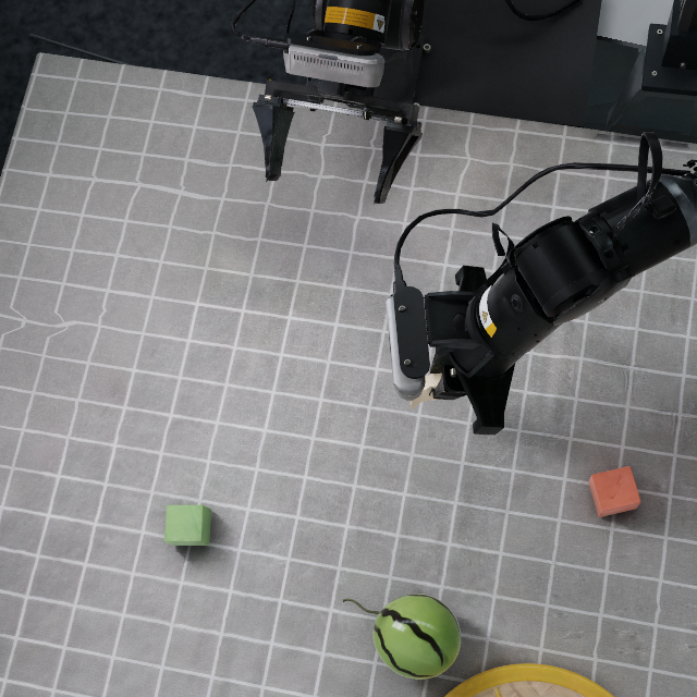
[request] How far would I have to move to get from the green cube block at pixel (185, 525) to the orange cube block at pixel (612, 492) in a straight line (mm)?
[reply] 386 mm
[request] I need to know which of the spot at pixel (465, 166) and the green watermelon at pixel (406, 649) is farther from the camera.
[reply] the spot at pixel (465, 166)
[request] Please give distance of the spot at pixel (640, 624) from the green watermelon at pixel (406, 649). Answer in mm.
[reply] 217 mm
